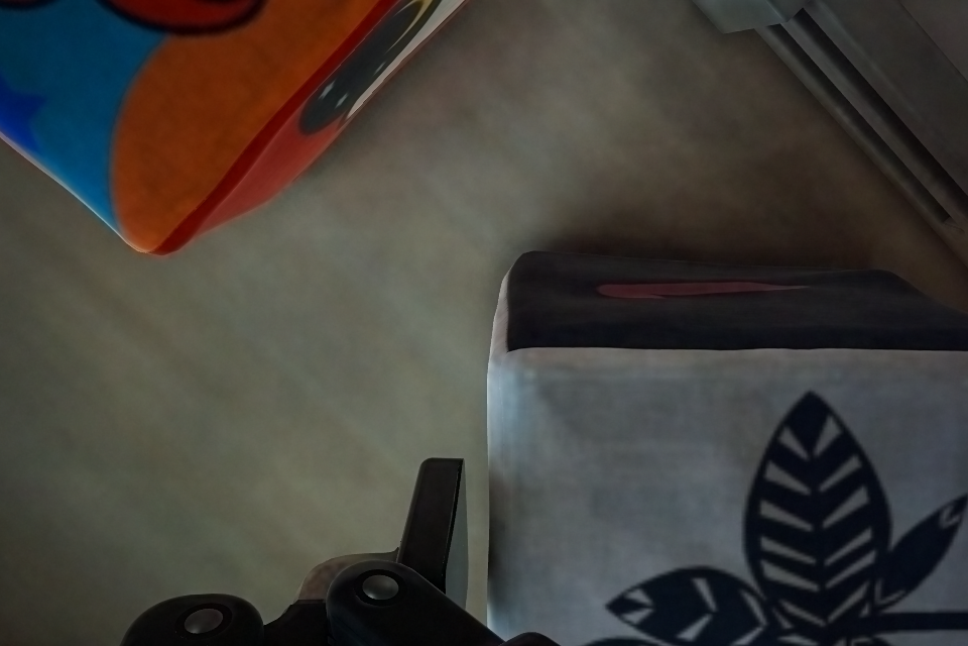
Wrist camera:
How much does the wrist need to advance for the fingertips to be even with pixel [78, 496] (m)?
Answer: 0.046 m
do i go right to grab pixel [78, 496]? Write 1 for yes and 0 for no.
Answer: 0
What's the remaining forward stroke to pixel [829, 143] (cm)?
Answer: 4.9 cm
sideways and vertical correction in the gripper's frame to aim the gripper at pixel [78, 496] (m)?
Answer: left by 0.137 m / down by 0.027 m
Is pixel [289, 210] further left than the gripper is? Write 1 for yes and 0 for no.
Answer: 1
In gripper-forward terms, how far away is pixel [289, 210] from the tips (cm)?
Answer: 4.8 cm
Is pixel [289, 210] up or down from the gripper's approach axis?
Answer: up
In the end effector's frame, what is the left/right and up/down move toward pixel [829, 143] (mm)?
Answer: right by 29 mm / up by 53 mm
